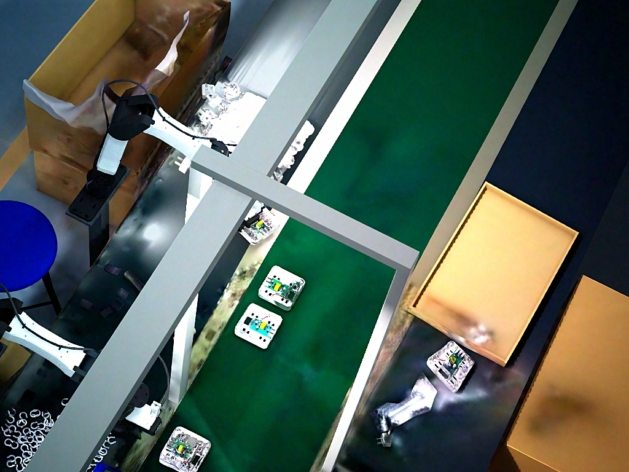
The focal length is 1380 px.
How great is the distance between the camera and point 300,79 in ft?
8.817

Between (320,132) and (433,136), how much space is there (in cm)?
33.1

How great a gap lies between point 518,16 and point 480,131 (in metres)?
0.467

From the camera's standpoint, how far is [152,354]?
2.360 metres

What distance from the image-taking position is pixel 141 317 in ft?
7.850

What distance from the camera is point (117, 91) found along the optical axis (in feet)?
14.424

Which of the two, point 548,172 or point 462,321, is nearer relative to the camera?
point 462,321

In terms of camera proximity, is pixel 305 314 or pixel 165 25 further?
pixel 165 25

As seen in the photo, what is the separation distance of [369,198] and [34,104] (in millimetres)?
1032

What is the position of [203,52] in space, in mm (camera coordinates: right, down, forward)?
(-340, -562, 4223)

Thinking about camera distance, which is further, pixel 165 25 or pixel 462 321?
pixel 165 25

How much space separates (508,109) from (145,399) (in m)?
1.545

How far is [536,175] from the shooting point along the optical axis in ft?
13.085

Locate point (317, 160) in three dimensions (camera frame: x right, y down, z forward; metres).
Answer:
(0.010, -0.215, 3.916)

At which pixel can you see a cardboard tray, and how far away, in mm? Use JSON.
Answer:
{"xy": [481, 259], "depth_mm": 3813}

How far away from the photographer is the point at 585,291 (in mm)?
3850

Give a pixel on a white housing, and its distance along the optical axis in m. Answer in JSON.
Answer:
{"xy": [280, 286], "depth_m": 3.687}

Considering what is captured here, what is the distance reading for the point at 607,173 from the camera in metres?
4.023

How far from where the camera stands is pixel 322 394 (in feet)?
11.697
